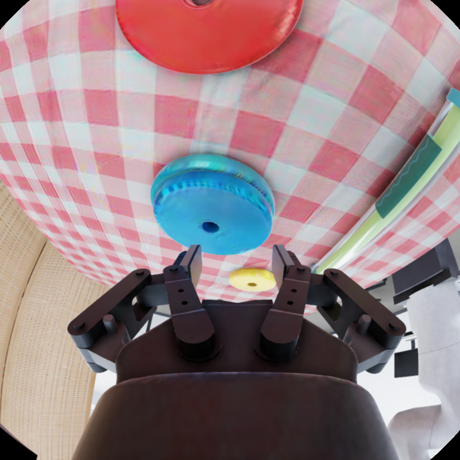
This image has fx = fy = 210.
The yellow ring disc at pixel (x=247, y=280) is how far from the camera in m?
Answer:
0.319 meters
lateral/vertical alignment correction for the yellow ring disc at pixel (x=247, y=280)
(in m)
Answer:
right by 0.018 meters; down by 0.104 meters
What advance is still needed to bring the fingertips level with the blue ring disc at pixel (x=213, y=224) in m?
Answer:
0.046 meters
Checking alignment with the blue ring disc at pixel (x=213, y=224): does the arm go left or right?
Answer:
left
